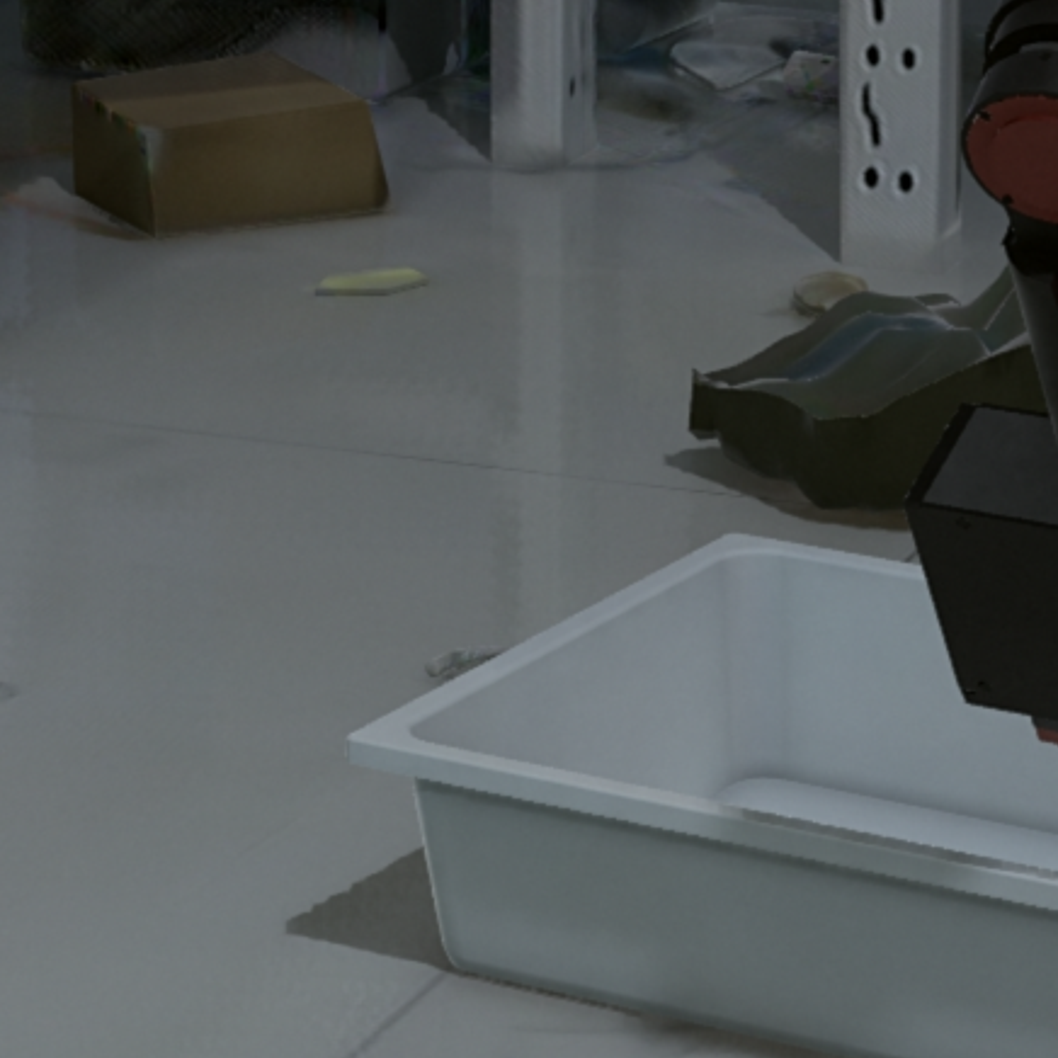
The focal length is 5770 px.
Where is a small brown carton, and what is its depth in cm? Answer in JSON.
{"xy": [173, 161], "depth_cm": 275.6}
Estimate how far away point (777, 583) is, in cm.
204.4
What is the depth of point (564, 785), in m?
1.82
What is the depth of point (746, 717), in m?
2.05
